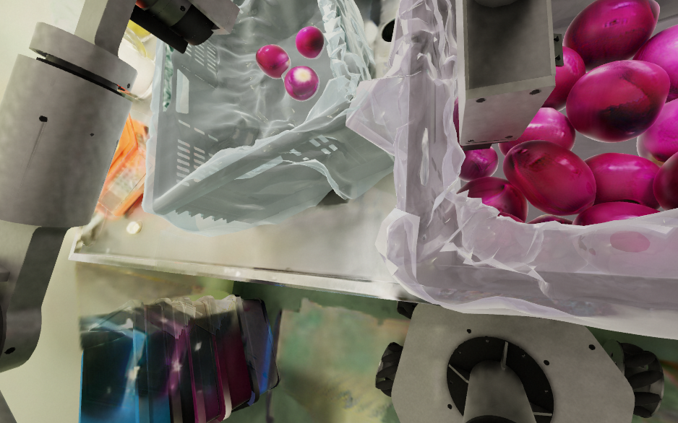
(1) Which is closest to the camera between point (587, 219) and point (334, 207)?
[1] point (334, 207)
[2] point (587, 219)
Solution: [2] point (587, 219)
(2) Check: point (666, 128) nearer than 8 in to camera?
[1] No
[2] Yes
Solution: [1] No
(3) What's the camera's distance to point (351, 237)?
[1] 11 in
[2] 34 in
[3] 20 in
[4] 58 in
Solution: [3] 20 in
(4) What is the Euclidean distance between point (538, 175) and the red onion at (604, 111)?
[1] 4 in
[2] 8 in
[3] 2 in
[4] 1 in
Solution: [1] 4 in
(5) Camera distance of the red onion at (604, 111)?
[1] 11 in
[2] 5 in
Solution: [1] 11 in
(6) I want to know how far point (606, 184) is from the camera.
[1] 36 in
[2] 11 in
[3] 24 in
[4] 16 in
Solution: [2] 11 in
